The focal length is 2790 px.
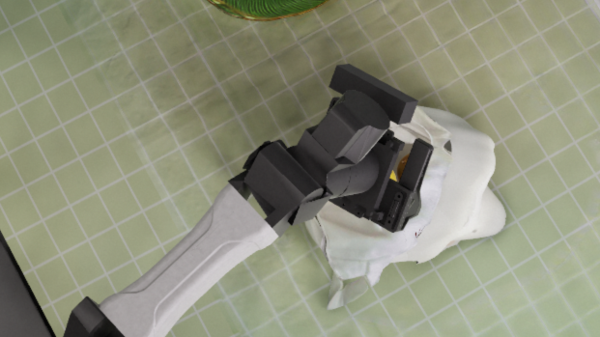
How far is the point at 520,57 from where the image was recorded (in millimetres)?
3290

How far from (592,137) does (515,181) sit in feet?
0.344

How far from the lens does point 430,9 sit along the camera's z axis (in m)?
3.312

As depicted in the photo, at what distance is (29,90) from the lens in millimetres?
3305

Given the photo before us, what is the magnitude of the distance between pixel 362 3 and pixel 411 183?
1.550 ft

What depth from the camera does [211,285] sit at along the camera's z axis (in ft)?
9.103

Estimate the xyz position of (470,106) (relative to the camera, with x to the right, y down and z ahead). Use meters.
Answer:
(0.200, -0.073, 3.276)

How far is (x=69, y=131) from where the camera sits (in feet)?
10.789

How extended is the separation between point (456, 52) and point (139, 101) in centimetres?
37.9

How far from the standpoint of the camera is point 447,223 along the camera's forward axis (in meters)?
3.143

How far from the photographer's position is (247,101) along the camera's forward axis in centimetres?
328.9

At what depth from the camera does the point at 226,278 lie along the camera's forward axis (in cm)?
323.0

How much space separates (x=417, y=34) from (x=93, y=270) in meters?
0.476

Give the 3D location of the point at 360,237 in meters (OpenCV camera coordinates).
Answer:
(0.068, 0.077, 3.136)

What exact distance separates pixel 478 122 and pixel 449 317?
0.237 meters

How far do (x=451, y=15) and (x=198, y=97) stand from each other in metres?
0.316

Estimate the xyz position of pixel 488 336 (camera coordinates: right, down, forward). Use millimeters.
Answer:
(216, 193, 3198)

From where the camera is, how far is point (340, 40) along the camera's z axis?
3306mm
